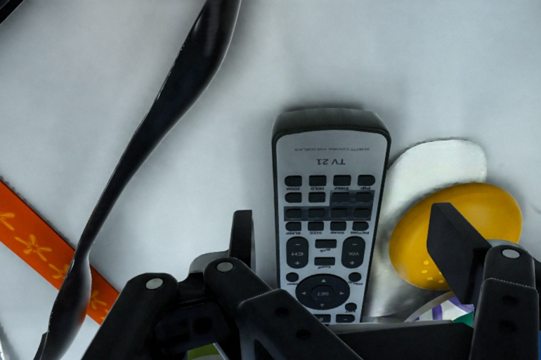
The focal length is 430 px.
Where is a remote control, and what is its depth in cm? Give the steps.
Location: (315, 187)
Opposite edges: (274, 217), (379, 217)
Size in pixels = 379 − 274 = 105 px
True size ≈ 4.8 cm
Depth = focal length × true size / size in pixels = 430 × 4.8 / 105 = 19.7 cm
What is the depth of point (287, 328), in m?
0.091
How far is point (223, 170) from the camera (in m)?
0.206
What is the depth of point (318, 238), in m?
0.209
